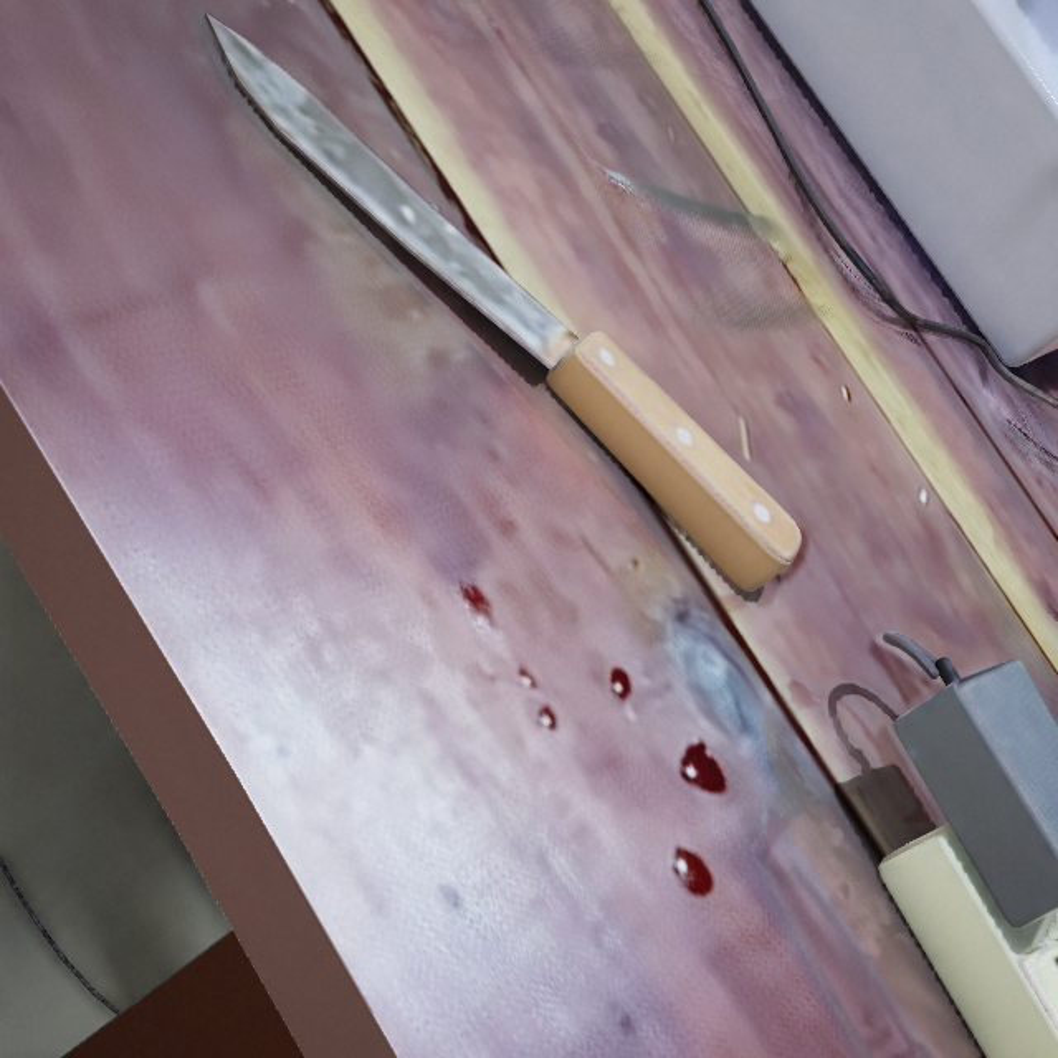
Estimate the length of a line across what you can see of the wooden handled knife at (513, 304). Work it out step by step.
True size ≈ 23.3 cm
Opposite edges: (243, 38), (783, 570)
Apparent size = sqrt((783 - 243)^2 + (570 - 38)^2) = 758 px
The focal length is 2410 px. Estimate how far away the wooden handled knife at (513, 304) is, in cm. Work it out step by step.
Distance = focal length * true size / apparent size = 2410 * 23.3 / 758 = 74.1 cm
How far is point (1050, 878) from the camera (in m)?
0.69
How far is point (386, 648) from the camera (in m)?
0.63
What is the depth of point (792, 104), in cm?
96.3
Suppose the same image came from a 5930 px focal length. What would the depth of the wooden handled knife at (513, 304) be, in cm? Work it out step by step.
Distance = focal length * true size / apparent size = 5930 * 23.3 / 758 = 182.3 cm
